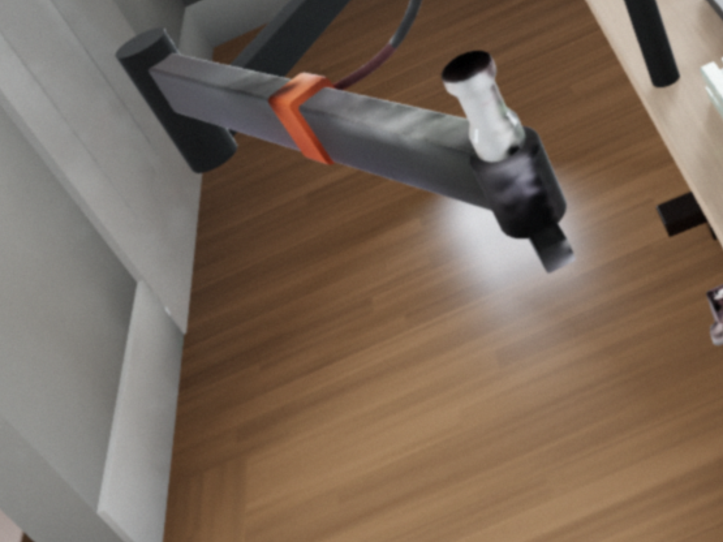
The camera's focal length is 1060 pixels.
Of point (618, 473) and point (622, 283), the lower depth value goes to point (618, 473).
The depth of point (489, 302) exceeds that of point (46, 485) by 0.28 meters.
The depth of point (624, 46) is 1.16 meters.
